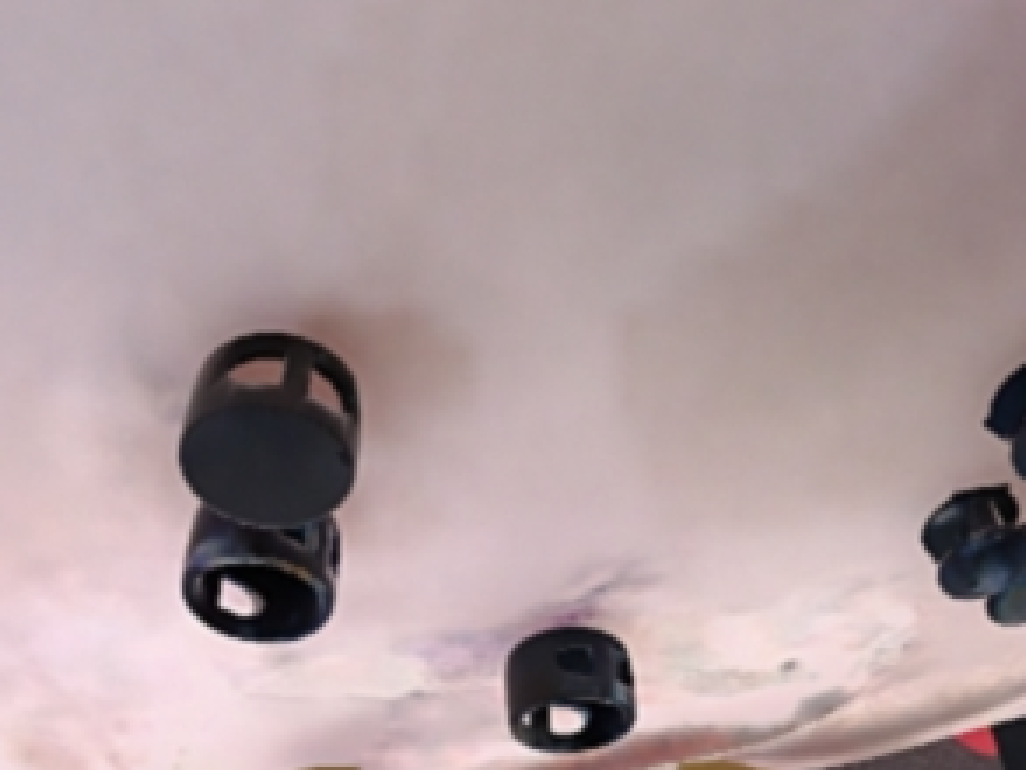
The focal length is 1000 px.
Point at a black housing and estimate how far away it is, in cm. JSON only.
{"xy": [278, 474], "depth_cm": 8.6}
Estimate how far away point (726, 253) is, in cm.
8.6
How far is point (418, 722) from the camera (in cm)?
13.8
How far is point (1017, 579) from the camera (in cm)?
11.3
